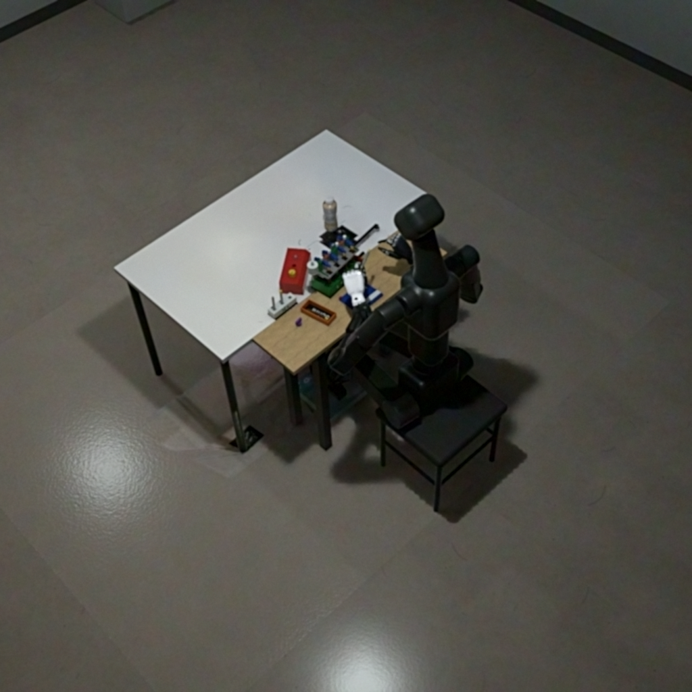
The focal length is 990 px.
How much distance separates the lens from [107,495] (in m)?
4.574

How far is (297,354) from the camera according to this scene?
4092 millimetres

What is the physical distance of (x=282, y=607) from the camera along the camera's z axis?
13.776ft

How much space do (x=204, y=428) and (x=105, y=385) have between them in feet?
1.946

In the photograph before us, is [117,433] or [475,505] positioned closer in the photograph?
[475,505]

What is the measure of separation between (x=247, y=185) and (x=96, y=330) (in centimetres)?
117.8

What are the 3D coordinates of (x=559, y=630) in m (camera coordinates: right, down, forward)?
(0.885, 1.182, 4.094)

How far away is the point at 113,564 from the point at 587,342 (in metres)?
2.563

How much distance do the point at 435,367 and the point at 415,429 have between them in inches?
11.49

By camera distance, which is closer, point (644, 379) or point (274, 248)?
point (274, 248)

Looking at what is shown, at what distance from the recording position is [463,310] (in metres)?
5.212

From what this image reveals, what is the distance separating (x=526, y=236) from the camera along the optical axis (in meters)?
5.543

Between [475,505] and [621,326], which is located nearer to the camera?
[475,505]

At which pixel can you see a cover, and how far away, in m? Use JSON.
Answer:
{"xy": [291, 282], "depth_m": 4.250}

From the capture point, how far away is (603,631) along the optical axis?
4.086 metres

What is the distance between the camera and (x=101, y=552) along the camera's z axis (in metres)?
4.389

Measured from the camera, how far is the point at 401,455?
14.450ft

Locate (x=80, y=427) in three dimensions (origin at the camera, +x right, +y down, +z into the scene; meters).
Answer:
(-1.299, 0.398, 4.819)

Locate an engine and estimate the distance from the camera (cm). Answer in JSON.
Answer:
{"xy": [334, 255], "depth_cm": 419.0}

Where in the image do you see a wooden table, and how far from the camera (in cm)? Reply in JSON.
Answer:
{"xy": [296, 339], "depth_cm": 414.2}
